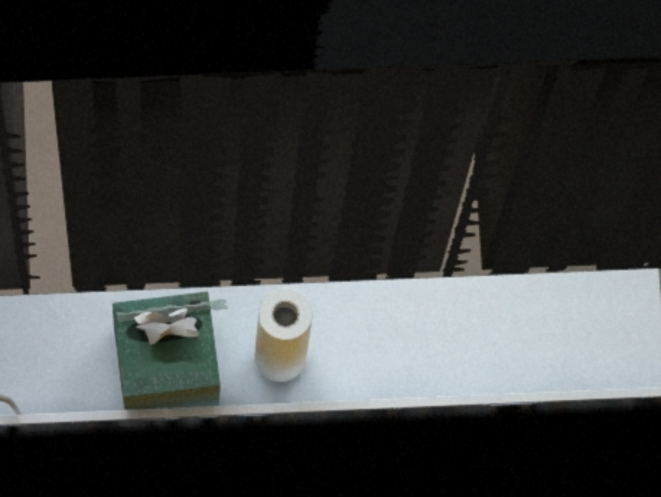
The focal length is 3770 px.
Q: Work out how far the white paper towel roll at (280, 305) is from the camera's viewpoint.
A. 2.1 meters
B. 4.4 meters
C. 0.5 meters
D. 1.0 meters
A: B
Q: Tell me which of the spot at pixel (580, 460) and the spot at pixel (641, 101) sits nearer to the lens.
A. the spot at pixel (641, 101)
B. the spot at pixel (580, 460)
A: A
Q: How far from the camera would you say the green tissue box at (160, 330) is?
A. 7.1 meters
B. 11.2 meters
C. 4.5 meters
D. 17.7 meters
A: C
Q: Give me the depth of the spot at pixel (612, 450).
A. 9.8 meters
B. 6.9 meters
C. 4.9 meters
A: C
Q: From where the camera is, is the spot at pixel (554, 429) the more distant one compared to the spot at pixel (374, 49)?
A. No
B. Yes
A: B
Q: Guess how far the spot at pixel (139, 476) is from the lens.
A. 7.5 meters
B. 4.9 meters
A: B
Q: I want to know how far the spot at pixel (306, 441) is from the camera.
A. 4.7 meters
B. 2.4 meters
C. 1.7 meters
D. 3.4 meters
A: A
